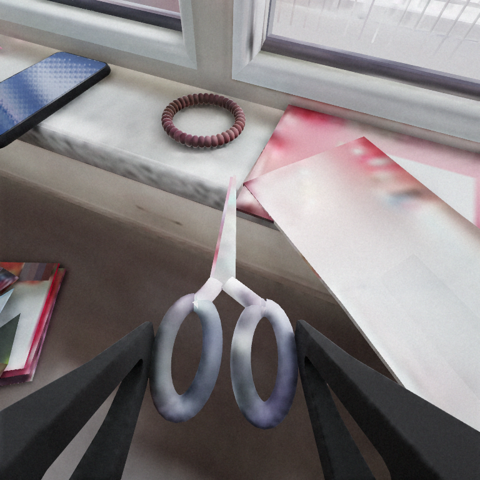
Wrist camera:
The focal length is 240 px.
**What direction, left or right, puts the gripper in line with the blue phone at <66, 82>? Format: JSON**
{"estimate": "left"}

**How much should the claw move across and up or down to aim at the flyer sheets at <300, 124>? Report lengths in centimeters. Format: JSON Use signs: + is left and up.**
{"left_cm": -7.4, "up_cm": 9.6}

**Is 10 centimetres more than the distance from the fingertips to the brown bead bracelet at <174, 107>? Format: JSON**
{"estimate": false}

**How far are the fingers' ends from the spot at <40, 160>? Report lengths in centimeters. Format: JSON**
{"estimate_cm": 39.7}

